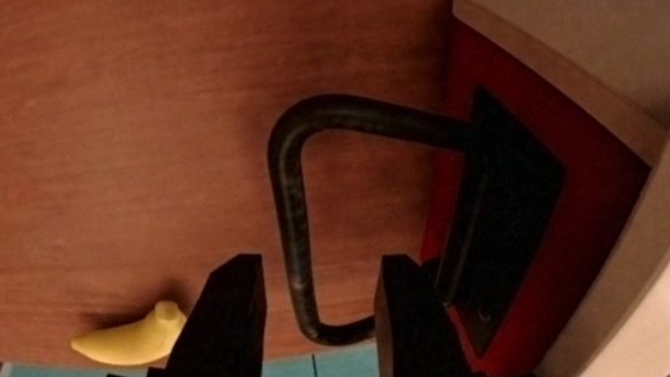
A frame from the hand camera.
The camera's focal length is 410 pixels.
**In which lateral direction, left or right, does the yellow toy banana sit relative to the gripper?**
left

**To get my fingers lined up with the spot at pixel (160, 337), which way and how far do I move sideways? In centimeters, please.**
left 7.5

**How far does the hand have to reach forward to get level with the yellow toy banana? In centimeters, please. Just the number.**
1.7

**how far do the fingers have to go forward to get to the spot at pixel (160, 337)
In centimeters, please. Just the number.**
1.8

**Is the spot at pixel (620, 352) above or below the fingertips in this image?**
below

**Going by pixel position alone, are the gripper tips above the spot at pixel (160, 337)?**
yes

